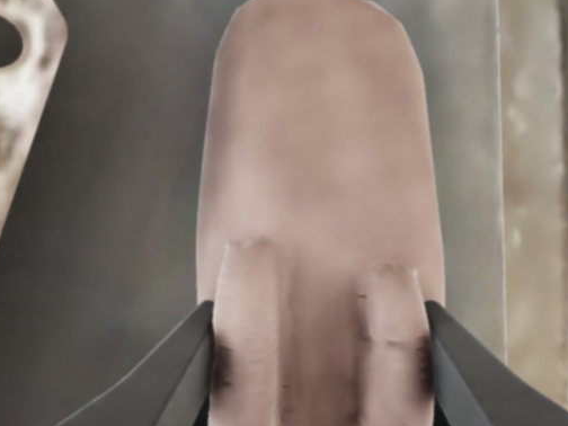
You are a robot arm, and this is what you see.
Measured from the camera, point (400, 354) is 102mm away.
From the look of it, point (161, 213) is 203mm from the camera.
The z-distance from the camera to point (34, 202) is 204mm.
